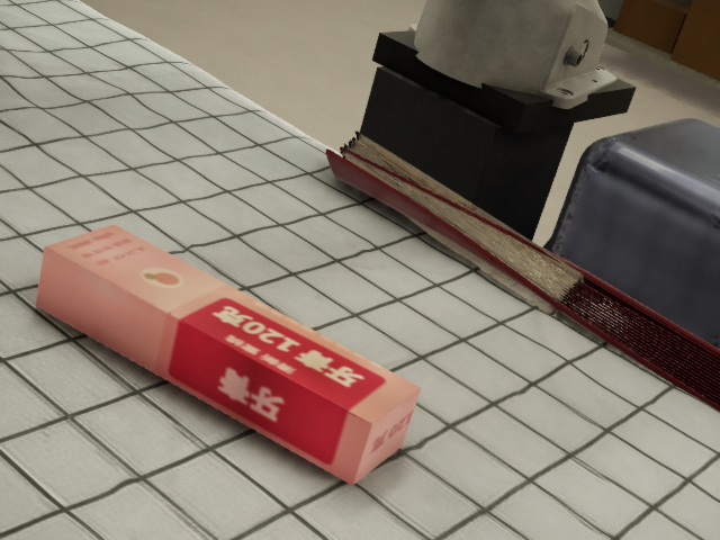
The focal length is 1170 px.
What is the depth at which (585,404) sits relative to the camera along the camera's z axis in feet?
2.028

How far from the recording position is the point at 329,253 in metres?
0.700

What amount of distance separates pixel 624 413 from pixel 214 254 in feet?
0.797

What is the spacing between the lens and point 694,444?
0.609 metres

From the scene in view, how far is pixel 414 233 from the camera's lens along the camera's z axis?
2.473 feet

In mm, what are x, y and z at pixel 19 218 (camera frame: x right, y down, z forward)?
(-187, -28, 642)

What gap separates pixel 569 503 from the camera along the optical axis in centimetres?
53.4

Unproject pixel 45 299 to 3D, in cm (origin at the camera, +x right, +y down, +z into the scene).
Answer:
(-15.1, 1.4, 56.2)

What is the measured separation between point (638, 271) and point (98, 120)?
0.444 m

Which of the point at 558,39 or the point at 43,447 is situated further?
the point at 558,39

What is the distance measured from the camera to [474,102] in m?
1.029

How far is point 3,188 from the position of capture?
26.33 inches

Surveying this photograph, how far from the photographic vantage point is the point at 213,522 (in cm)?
46.1

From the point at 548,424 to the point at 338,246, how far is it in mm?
186

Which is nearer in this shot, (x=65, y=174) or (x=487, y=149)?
(x=65, y=174)

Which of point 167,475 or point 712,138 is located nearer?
point 167,475

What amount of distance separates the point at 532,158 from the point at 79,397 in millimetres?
661
